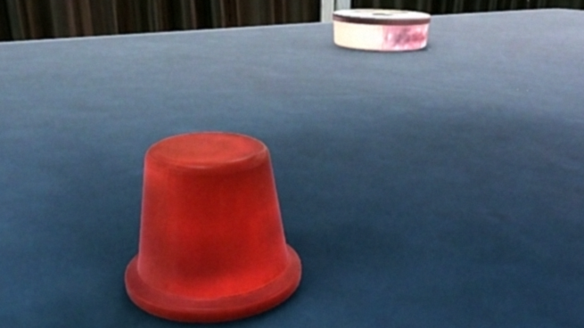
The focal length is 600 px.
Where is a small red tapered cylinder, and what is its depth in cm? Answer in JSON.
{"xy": [230, 258], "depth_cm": 10.2}
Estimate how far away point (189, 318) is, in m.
0.102
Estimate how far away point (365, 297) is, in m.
0.113
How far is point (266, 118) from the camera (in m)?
0.236
